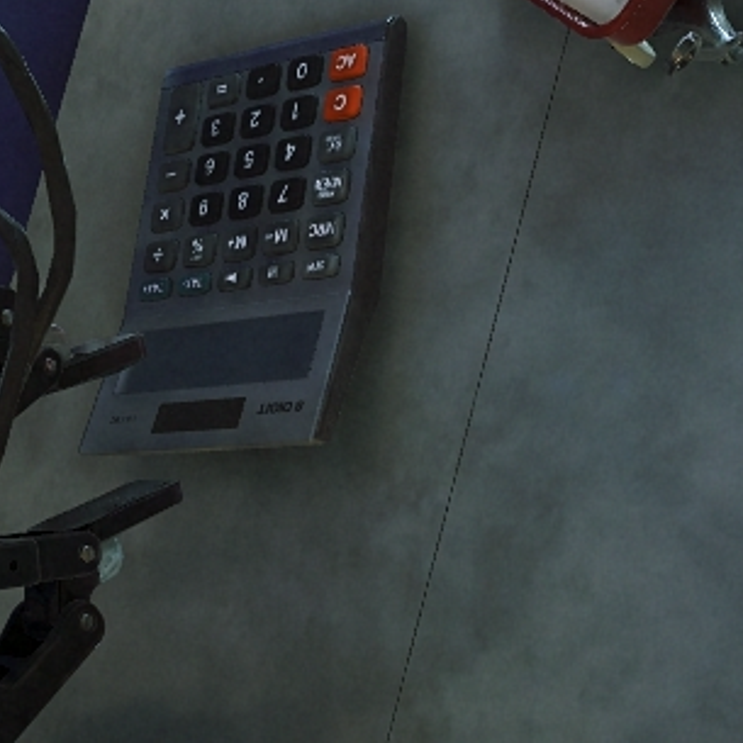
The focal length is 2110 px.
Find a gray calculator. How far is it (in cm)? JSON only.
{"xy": [254, 220], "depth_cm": 66.9}
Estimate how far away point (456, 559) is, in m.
0.600
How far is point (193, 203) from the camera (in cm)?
68.9
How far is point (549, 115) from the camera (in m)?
0.618
